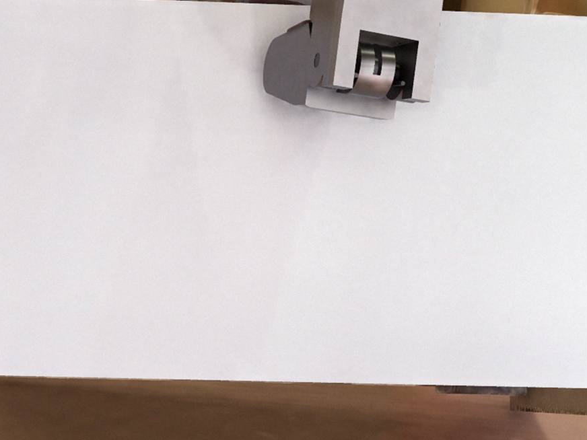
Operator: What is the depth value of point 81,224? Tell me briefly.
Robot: Maybe 37.4 cm.
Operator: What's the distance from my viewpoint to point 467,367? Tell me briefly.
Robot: 37.5 cm or so.
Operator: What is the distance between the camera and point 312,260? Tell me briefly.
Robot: I'd estimate 37.8 cm.
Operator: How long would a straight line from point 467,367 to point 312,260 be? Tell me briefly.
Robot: Just about 7.1 cm.
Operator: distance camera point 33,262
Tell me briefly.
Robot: It's roughly 37.1 cm from the lens.
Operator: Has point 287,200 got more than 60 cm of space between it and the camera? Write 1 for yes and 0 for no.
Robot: 0
